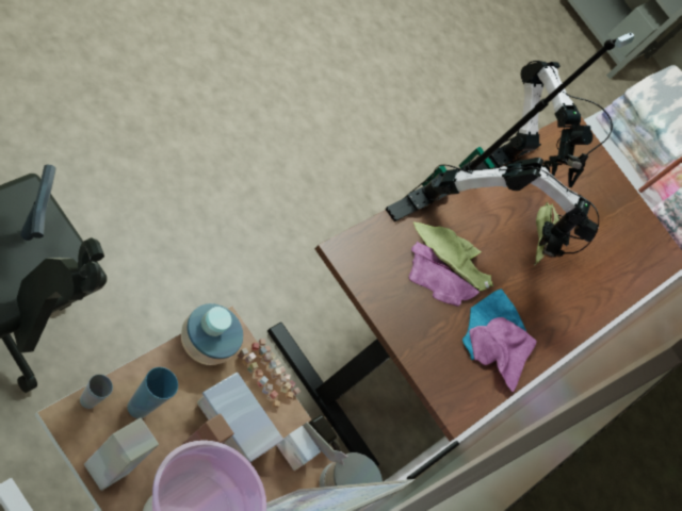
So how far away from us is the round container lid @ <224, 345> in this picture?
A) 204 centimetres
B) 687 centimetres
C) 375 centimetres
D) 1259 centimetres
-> C) 375 centimetres
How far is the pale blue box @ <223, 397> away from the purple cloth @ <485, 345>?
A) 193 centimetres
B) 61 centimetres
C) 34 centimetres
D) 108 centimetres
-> D) 108 centimetres
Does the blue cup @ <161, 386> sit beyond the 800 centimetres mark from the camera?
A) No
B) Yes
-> A) No
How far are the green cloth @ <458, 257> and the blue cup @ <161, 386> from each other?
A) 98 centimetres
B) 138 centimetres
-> B) 138 centimetres
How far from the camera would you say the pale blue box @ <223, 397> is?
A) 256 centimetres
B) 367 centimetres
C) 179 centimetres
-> B) 367 centimetres
